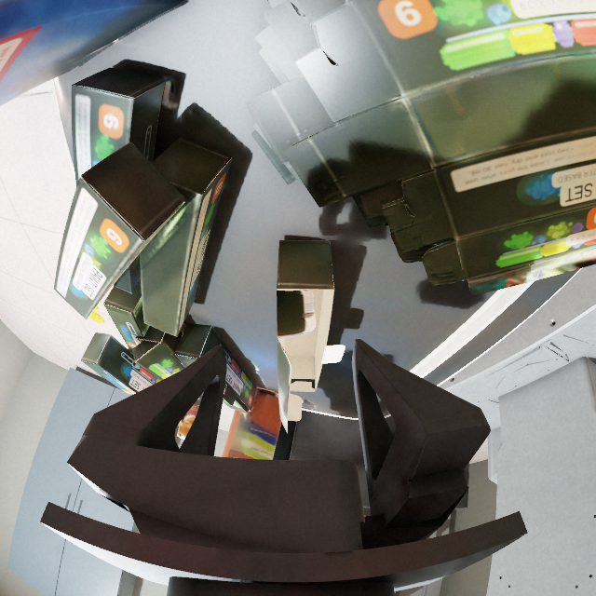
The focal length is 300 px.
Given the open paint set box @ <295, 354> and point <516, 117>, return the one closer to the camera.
point <516, 117>
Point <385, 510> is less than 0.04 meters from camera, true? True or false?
false
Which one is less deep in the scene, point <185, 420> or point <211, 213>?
point <211, 213>
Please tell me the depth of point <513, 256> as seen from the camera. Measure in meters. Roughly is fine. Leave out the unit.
0.13
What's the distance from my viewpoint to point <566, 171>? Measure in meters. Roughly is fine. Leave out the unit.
0.09
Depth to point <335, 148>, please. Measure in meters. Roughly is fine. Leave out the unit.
0.11
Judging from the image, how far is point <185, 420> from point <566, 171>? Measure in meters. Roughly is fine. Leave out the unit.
0.49
